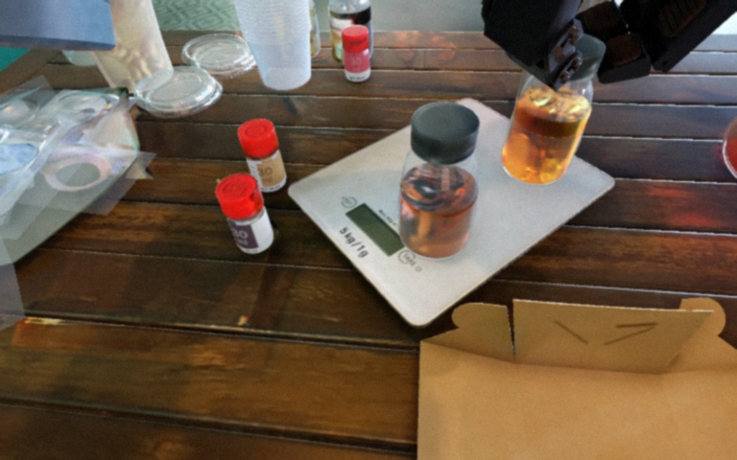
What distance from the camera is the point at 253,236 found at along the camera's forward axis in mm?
278

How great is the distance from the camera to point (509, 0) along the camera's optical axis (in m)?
0.16

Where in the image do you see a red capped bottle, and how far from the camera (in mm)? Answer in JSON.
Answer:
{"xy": [251, 239], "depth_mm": 280}

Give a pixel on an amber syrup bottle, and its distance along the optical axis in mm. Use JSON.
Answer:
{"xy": [439, 208], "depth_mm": 224}

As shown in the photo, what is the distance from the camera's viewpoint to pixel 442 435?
0.21 m

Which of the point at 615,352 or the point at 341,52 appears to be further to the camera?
the point at 341,52

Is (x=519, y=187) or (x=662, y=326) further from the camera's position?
(x=519, y=187)

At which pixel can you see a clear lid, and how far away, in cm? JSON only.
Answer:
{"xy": [221, 50], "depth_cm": 45.4}

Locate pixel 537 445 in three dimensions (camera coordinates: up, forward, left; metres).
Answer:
(-0.102, 0.204, -0.080)

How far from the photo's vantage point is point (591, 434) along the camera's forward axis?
8.12 inches

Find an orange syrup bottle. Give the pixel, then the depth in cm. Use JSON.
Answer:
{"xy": [531, 141], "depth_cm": 26.1}

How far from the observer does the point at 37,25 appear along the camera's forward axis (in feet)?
0.47

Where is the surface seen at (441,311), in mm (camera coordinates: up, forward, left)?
(-45, 237, -40)

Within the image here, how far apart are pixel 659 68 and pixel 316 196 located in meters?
0.21

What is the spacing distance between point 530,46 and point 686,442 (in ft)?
0.64

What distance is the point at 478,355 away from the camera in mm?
236

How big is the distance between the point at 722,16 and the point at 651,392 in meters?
0.18

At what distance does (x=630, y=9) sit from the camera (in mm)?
243

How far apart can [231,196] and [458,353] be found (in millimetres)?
157

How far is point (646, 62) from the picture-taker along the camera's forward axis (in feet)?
0.76

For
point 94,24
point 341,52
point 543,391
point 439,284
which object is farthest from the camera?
point 341,52
